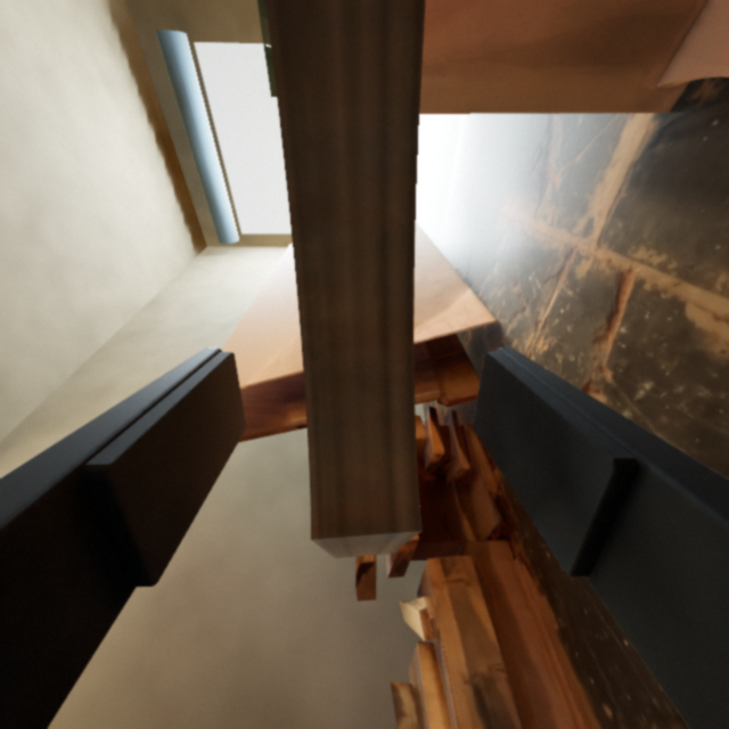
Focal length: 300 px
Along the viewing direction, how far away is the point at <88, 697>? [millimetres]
about 1141 millimetres
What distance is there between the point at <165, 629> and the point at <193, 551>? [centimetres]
about 29.8 centimetres
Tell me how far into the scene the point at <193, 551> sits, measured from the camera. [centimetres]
about 151.6 centimetres
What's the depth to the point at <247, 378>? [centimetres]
about 120.2 centimetres
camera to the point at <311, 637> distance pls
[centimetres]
about 127.7 centimetres
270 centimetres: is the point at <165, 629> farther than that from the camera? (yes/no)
no
